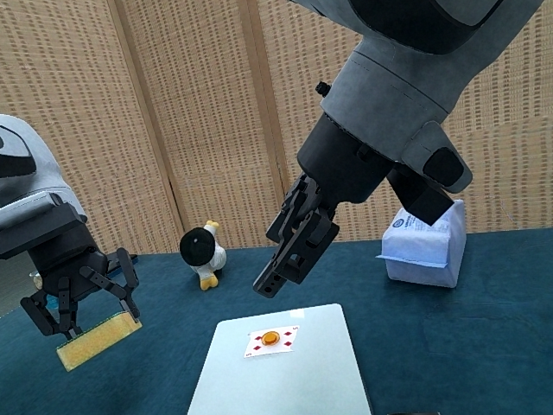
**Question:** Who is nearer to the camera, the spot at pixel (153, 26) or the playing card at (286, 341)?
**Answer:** the playing card at (286, 341)

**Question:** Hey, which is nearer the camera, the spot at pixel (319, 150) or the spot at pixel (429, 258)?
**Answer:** the spot at pixel (319, 150)

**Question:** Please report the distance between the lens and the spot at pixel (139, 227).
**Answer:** about 1186 millimeters

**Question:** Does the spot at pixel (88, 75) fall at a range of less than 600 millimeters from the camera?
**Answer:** no

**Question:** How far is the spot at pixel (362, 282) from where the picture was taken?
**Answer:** about 600 millimeters

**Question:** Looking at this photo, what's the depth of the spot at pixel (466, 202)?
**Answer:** about 949 millimeters

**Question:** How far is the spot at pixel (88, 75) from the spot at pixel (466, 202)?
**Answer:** about 1290 millimeters

